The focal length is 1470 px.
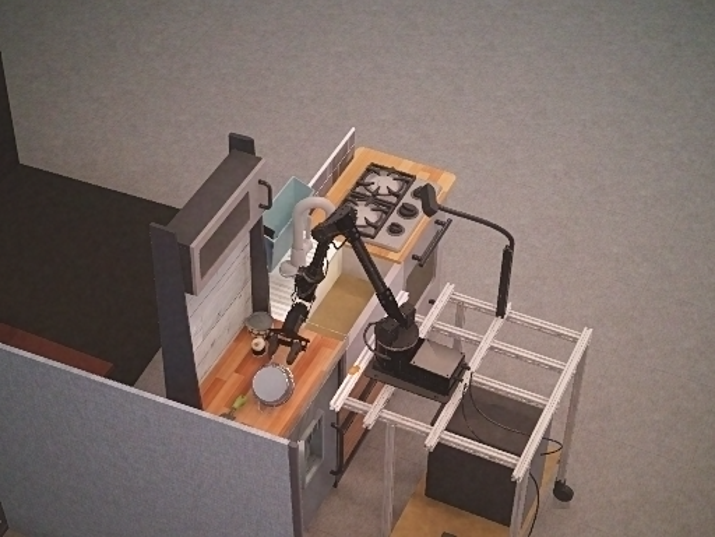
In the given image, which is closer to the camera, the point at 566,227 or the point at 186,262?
the point at 186,262

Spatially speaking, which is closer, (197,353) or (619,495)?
(197,353)

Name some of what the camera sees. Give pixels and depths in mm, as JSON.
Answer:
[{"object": "microwave door", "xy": [240, 221], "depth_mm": 3134}, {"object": "silver metal pot", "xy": [278, 383], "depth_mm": 3241}, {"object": "tap spout", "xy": [296, 223], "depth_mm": 3482}]

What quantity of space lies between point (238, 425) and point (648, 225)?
6.730 feet

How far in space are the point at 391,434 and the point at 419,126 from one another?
192.0 centimetres

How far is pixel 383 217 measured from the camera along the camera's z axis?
3.752 meters

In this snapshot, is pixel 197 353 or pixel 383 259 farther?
pixel 383 259

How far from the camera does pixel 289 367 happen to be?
11.059ft

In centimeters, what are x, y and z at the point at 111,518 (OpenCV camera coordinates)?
(-57.3, 58.0, 340.9)

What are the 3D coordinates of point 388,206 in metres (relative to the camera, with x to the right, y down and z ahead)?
(0.081, -0.160, 3.774)

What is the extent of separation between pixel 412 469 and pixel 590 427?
50.7 centimetres

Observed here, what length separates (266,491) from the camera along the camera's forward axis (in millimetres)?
3059

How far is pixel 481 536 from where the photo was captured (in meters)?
3.466

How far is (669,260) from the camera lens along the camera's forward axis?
4461 millimetres

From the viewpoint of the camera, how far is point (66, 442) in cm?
325.1

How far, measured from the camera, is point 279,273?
3577mm

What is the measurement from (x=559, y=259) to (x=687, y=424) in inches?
28.27

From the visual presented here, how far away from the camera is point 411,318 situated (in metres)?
3.192
